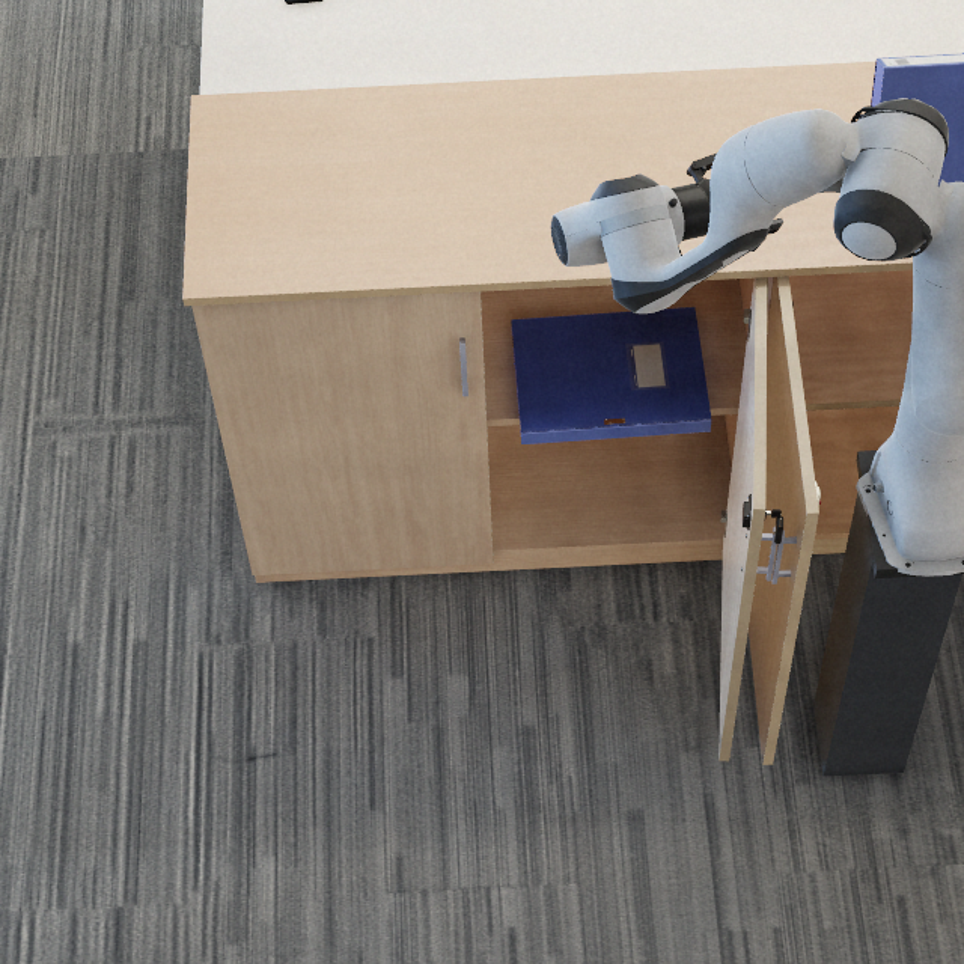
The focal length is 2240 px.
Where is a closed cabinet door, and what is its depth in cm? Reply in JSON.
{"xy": [342, 399], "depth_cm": 362.9}
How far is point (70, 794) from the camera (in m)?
3.918
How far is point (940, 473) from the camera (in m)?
3.114
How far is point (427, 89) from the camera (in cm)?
359.9
